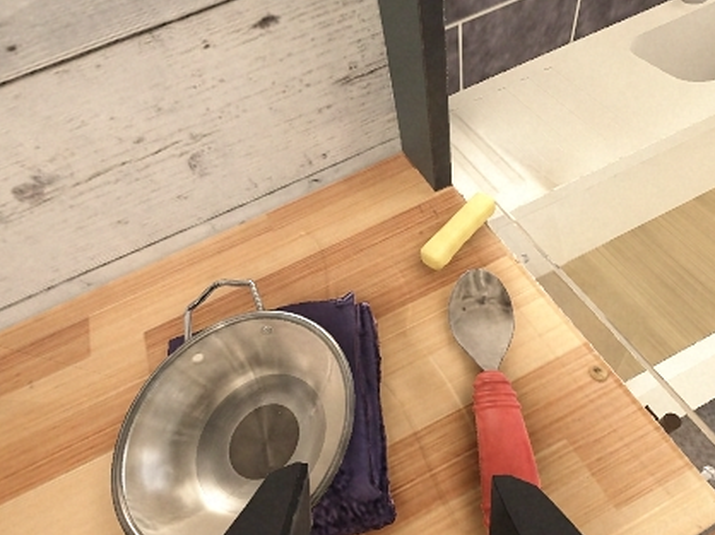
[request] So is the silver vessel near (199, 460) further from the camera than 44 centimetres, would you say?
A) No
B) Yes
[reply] A
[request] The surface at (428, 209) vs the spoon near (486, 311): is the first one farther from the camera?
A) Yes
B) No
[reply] A
